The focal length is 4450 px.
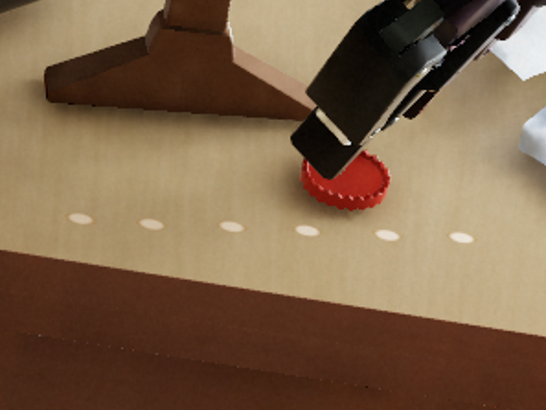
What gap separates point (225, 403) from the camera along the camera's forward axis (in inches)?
63.20

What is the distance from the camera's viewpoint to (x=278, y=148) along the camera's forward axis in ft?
5.317

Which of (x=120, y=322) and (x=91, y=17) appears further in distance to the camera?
(x=91, y=17)

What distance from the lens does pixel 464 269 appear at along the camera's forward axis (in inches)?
62.36

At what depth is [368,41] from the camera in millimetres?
1488

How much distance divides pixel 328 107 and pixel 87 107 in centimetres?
12.5

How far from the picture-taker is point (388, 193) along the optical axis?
161.1cm

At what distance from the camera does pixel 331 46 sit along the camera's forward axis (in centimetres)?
167.7

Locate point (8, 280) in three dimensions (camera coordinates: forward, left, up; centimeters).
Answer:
(155.3, 9.2, -2.6)

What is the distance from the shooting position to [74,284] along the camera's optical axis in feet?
5.097

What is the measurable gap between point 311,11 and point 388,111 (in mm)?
186

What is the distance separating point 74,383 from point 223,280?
0.081m

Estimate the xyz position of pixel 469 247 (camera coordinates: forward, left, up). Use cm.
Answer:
(159.5, -7.0, -1.5)

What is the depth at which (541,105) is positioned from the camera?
167.1 cm

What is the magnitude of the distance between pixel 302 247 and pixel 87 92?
103mm
